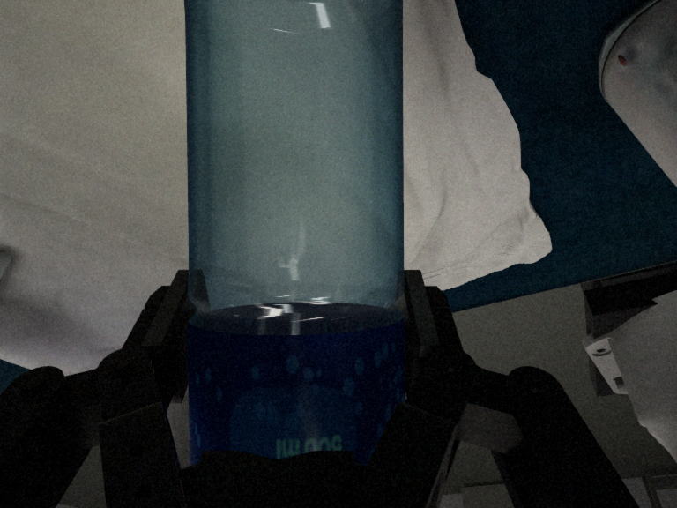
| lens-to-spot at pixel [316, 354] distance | 11.4 cm. |
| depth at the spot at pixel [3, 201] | 32.3 cm. |
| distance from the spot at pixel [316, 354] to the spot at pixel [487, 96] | 19.9 cm. |
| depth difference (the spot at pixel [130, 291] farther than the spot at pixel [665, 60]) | 20.4 cm. |
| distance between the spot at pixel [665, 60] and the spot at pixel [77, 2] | 25.7 cm. |
